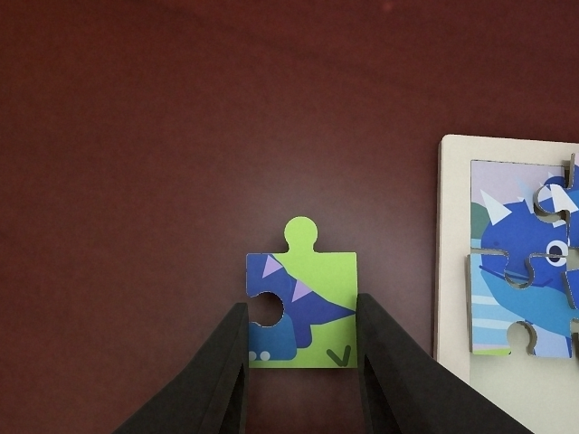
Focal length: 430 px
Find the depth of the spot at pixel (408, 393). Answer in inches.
roughly 2.6 inches
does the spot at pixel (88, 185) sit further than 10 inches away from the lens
nope
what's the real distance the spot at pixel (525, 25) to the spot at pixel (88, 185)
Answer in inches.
roughly 6.7 inches
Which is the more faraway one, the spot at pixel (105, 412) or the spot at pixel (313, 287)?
the spot at pixel (105, 412)
